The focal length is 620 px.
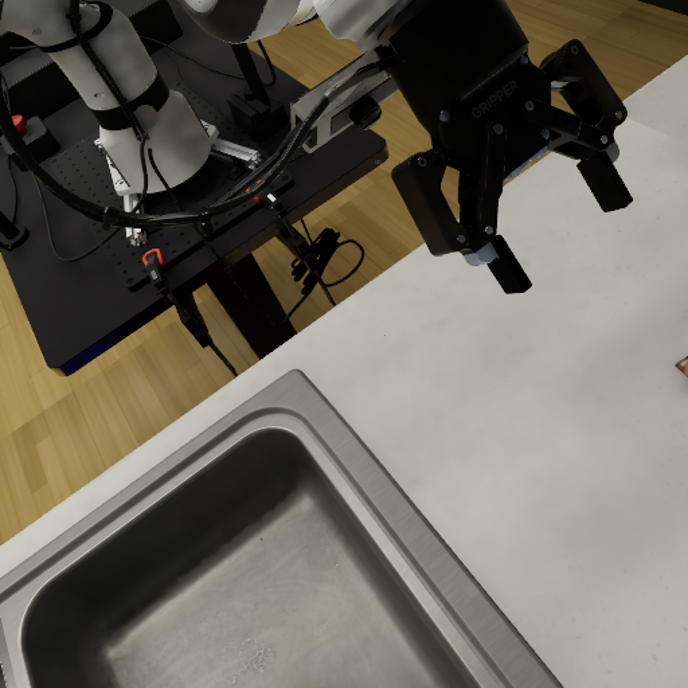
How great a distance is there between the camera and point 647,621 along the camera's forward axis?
0.496 metres

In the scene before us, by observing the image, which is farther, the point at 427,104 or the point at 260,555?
the point at 260,555

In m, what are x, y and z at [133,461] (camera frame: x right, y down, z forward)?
(-0.247, 0.138, 0.726)

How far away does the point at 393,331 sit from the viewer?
28.80 inches

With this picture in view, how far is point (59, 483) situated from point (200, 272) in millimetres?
1243

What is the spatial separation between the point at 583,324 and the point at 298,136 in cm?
43.9

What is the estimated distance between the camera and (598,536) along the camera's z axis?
0.542 m

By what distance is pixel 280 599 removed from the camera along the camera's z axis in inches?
28.17

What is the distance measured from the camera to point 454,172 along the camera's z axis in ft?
7.009

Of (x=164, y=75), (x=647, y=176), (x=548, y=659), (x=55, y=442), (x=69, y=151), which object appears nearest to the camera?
(x=548, y=659)

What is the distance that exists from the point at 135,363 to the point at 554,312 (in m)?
1.634

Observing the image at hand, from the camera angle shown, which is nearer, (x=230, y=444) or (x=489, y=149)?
(x=489, y=149)

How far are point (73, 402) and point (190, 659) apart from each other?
1491 mm

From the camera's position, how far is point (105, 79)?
0.807 meters

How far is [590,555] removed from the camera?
53.5 centimetres

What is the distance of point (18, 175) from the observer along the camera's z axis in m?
1.200

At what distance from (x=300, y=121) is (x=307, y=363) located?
0.366 m

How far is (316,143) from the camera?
0.427m

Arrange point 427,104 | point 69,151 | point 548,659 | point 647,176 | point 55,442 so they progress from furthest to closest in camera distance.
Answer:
point 55,442 > point 69,151 > point 647,176 > point 548,659 > point 427,104

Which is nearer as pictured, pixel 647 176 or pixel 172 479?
pixel 172 479

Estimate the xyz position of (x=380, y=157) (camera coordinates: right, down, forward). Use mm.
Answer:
(57, -289, 958)

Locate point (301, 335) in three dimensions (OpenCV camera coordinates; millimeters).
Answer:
(-52, -11, 767)

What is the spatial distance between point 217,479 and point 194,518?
6.1cm
